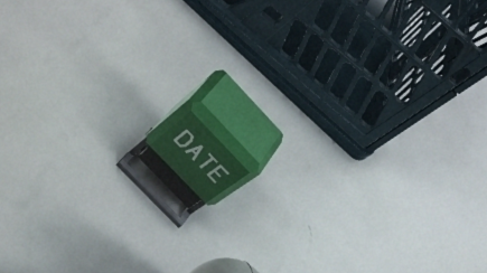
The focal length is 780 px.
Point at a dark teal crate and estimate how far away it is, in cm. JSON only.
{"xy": [288, 29], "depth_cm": 44.3}
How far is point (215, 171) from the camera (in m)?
0.34
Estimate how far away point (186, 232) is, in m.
0.37
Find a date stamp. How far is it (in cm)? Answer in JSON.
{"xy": [213, 139], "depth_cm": 32.6}
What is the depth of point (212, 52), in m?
0.44
